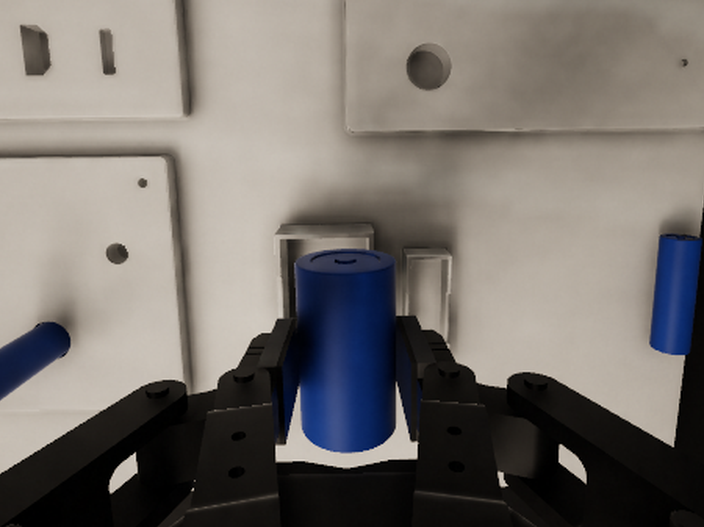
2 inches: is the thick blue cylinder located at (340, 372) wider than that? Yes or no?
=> No
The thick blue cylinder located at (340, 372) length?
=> The physical length of the thick blue cylinder located at (340, 372) comes to roughly 2.5 inches.
